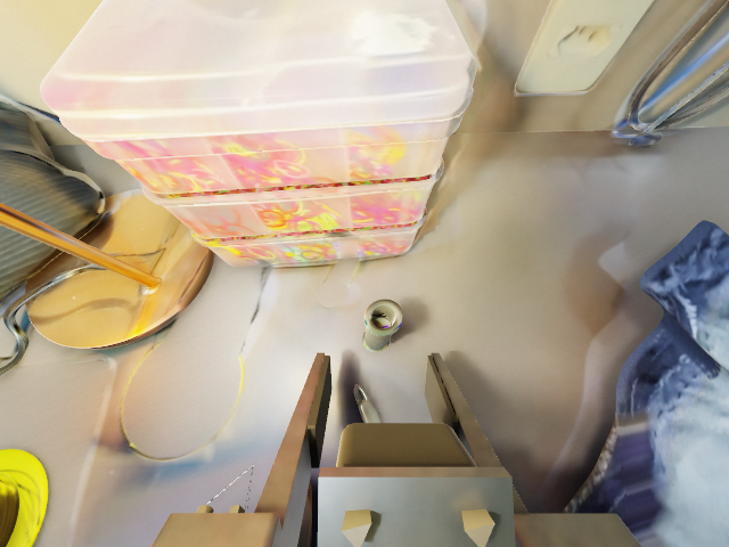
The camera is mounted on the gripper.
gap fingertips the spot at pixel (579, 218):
22.9 cm.
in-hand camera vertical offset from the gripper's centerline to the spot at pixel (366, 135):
Up by 11.4 cm.
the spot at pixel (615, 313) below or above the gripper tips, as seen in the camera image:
Above.
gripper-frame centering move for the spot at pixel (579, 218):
Right by 18.5 cm / up by 6.9 cm.
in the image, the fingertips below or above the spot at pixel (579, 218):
Below.
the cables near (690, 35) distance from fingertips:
33.4 cm.
